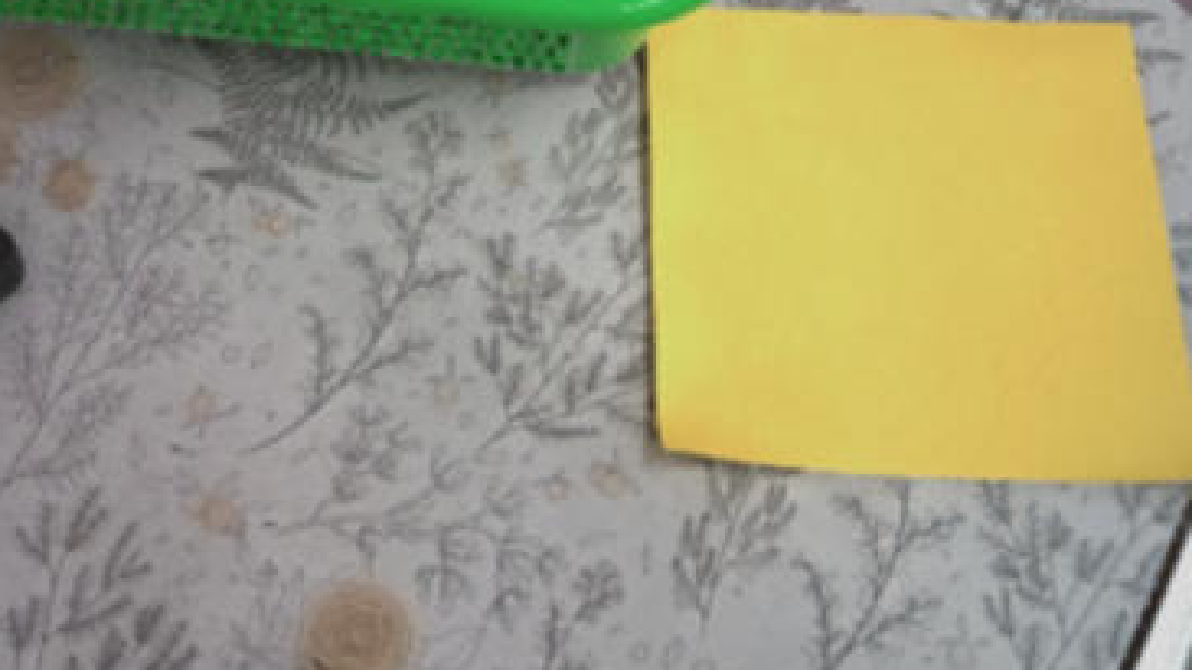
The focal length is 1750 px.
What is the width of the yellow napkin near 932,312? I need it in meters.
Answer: 0.20
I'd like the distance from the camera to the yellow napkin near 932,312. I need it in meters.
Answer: 0.67
